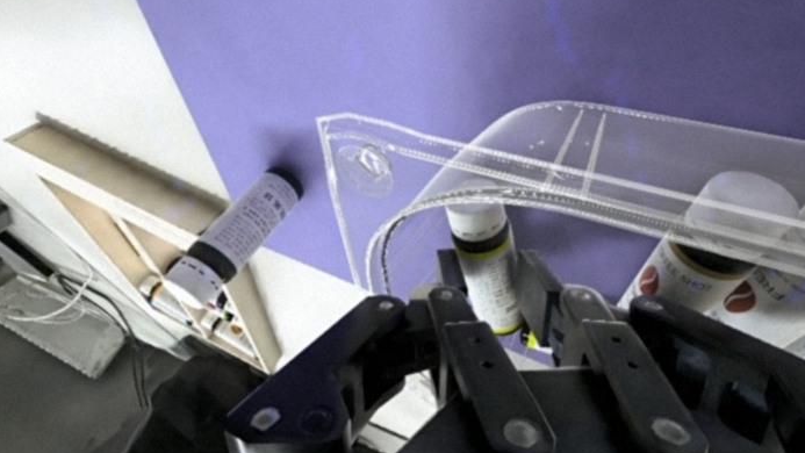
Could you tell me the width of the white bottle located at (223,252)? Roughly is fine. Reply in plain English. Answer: Measured across, the white bottle located at (223,252) comes to 0.02 m.
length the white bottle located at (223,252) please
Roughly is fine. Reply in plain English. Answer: At its longest, the white bottle located at (223,252) measures roughly 0.06 m.
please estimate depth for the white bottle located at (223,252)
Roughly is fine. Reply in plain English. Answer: In camera coordinates, the white bottle located at (223,252) has a depth of 0.19 m.
